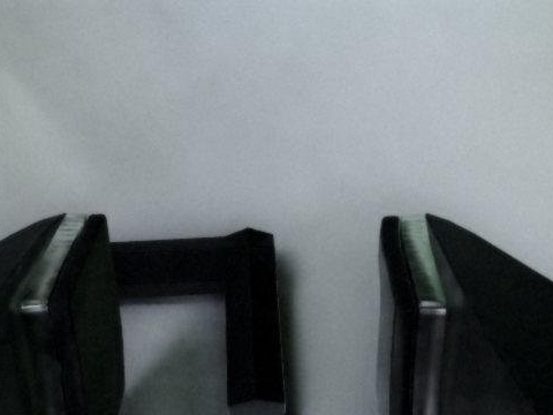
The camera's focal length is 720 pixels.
How far is the hex key near (262, 370) from me, looking through this camera? (Unit: inches) Reply in plain English. Answer: Measured from the camera, the hex key near (262, 370) is 3.9 in away.
What's the camera depth reading for the surface at (115, 51)? (Unit: inches) Reply in plain English. Answer: The surface at (115, 51) sits 5.9 in from the camera.
Which one is more in the foreground, the surface at (325, 281) or the surface at (32, 110)? Reply in plain English. Answer: Checking the surface at (325, 281) against the surface at (32, 110), the one with less depth is the surface at (325, 281).
is the surface at (540, 389) nearer to camera compared to the surface at (234, 310) Answer: Yes.
Find the distance between the hex key near (262, 370) and the surface at (234, 310). (Unit: inches) Reply in plain English. Answer: The estimated distance from the surface at (234, 310) to the hex key near (262, 370) is 0.4 in.
